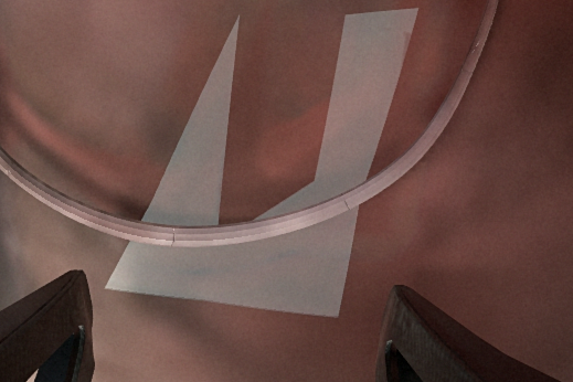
Prompt: Which vertical way does the arm shift, in its camera's picture, to aim straight at the spot at column 333, row 200?
Response: The gripper should go up.

Prompt: Along the tool's pointing axis, how far past the tip is the spot at column 333, row 200?
Response: 1.0 cm more.

Prompt: The spot at column 333, row 200 sideways from the fingers: how far?
Response: Looks like 2.1 cm to the right.

